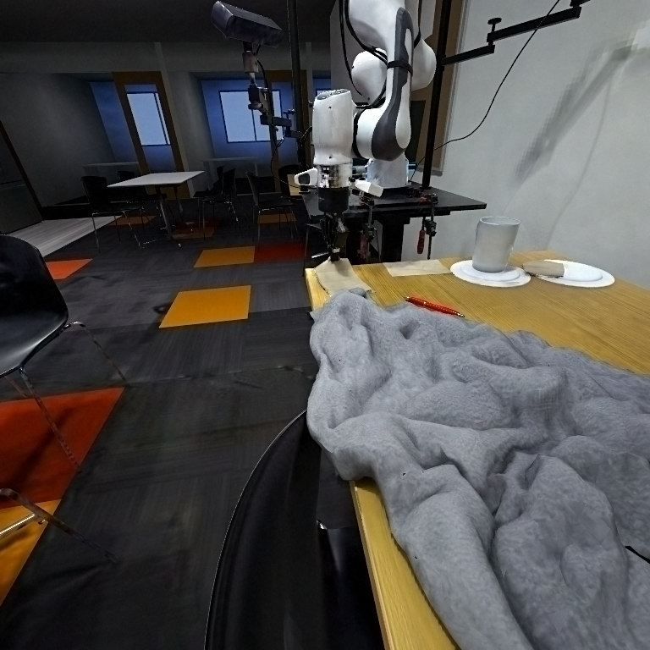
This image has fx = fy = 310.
The nearer to the camera, of the chair seen at (24, 276) and the white mug seen at (492, 233), is the white mug.
The chair seen at (24, 276) and the beige napkin seen at (409, 271) are 58.4 in apart.
Weighing the surface at (206, 387) against the surface at (577, 403) for camera distance, the nearer is the surface at (577, 403).
In camera coordinates, the beige napkin seen at (409, 271) has a depth of 33.0 in.
Comparing how far the surface at (477, 480) and the white round plate seen at (460, 270) are from the camera, the nearer is the surface at (477, 480).
Comparing the surface at (228, 344) and the surface at (487, 209), the smaller distance from the camera belongs to the surface at (487, 209).
The nearer to the camera, of the surface at (301, 179) and the surface at (197, 379), is the surface at (301, 179).
